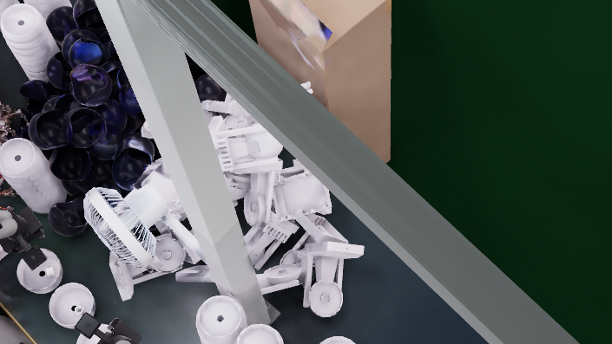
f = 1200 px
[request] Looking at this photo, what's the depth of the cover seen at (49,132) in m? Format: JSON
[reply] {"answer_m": 2.99}
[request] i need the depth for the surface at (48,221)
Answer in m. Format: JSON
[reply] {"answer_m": 3.12}
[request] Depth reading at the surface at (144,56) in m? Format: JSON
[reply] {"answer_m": 1.64}
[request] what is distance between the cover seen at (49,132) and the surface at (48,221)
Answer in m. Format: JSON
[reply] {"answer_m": 0.26}
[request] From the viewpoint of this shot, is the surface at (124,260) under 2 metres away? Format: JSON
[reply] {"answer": false}
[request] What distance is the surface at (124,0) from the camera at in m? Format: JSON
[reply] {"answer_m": 1.51}
